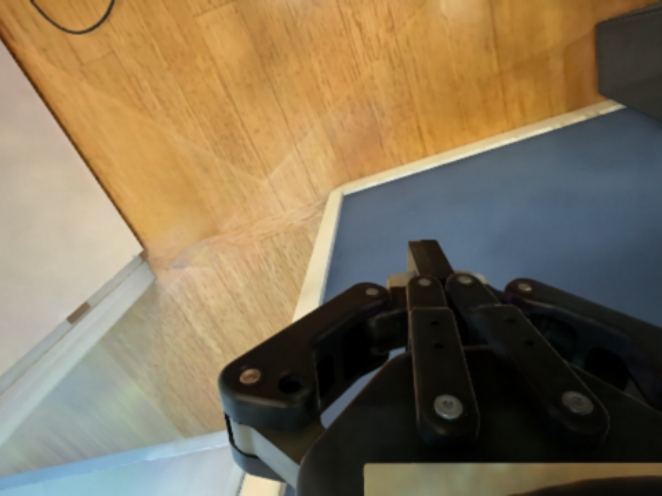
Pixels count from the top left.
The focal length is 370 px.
[request] Please report the distance between the lens and point (39, 230). (Unit: meters) Roughly is fine. Digits only.
[reply] 1.14
[request] how far away is point (333, 393) from point (424, 339)
(Unit: meters) Roughly is fine. Digits only.
[reply] 0.04
[request] Estimate the distance between the camera and point (550, 489). (Unit: meters) Roughly is fine. Digits only.
[reply] 0.04
[request] Compare the depth of point (333, 393) and point (556, 374); which is closer to the camera?
[reply] point (556, 374)
[request] Checking: how far is point (644, 324) from my camera right now? (Unit: meters) Roughly is fine. Digits only.
[reply] 0.09
